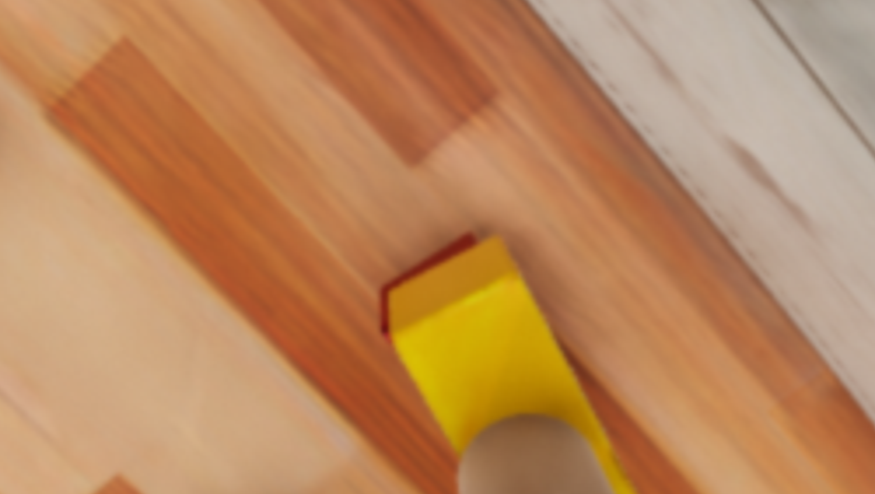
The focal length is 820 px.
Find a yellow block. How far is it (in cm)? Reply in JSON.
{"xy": [488, 345], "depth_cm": 16.1}
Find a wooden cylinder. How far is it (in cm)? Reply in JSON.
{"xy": [516, 453], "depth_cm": 15.0}
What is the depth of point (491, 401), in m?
0.163
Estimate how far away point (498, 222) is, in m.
0.215
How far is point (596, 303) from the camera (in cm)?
22.0
